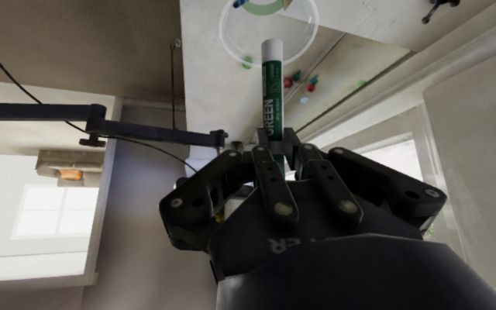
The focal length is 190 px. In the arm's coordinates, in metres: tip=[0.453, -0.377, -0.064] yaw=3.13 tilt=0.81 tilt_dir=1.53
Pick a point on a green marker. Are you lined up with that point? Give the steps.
Green marker: at (273, 49)
Where the gripper would land if lowered vertically: (272, 128)
Offset right in the image ≈ -0.002 m
Offset up in the image ≈ 0.036 m
Image right, in the arm's axes = (cos(yaw), sin(yaw)) = (cos(3.13), sin(3.13)) = (-1.000, 0.012)
Image up, in the arm's axes = (-sin(yaw), cos(yaw)) = (-0.012, -1.000)
Move = offset right * image right + offset up * image up = -0.002 * (-1.000, 0.012) + 0.036 * (-0.012, -1.000) = (0.002, -0.036) m
Target = tip + move = (0.453, -0.377) + (0.002, -0.036) = (0.455, -0.413) m
Length of the move = sqrt(0.002^2 + (-0.036)^2) = 0.036 m
Lined up (within 0.02 m)? 0.036 >= 0.02, so no
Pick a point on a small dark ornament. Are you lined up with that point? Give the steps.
Small dark ornament: at (438, 3)
Where the gripper would land if lowered vertically: (272, 128)
Offset right in the image ≈ 0.229 m
Offset up in the image ≈ -0.029 m (measured parallel to the ground, though from here the point appears above the landing spot)
Image right, in the arm's axes = (cos(yaw), sin(yaw)) = (cos(3.13), sin(3.13)) = (-1.000, 0.012)
Image up, in the arm's axes = (-sin(yaw), cos(yaw)) = (-0.012, -1.000)
Move = offset right * image right + offset up * image up = 0.229 * (-1.000, 0.012) + (-0.029) * (-0.012, -1.000) = (-0.229, 0.032) m
Target = tip + move = (0.453, -0.377) + (-0.229, 0.032) = (0.224, -0.345) m
Length of the move = sqrt((-0.229)^2 + 0.032^2) = 0.231 m
Lined up (within 0.02 m)? 0.231 >= 0.02, so no
